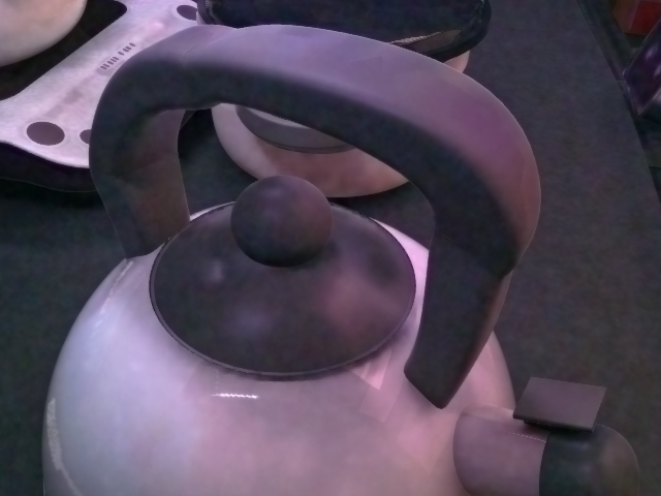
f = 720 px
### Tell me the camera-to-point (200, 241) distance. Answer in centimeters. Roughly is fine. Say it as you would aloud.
sixteen centimetres

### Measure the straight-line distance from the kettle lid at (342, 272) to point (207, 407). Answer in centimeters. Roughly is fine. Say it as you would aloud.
four centimetres

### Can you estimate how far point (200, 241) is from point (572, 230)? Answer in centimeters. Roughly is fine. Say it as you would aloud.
eighteen centimetres

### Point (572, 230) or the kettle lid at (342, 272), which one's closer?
the kettle lid at (342, 272)

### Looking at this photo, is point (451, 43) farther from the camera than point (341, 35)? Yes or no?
yes

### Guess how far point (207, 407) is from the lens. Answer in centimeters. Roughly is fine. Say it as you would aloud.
fourteen centimetres

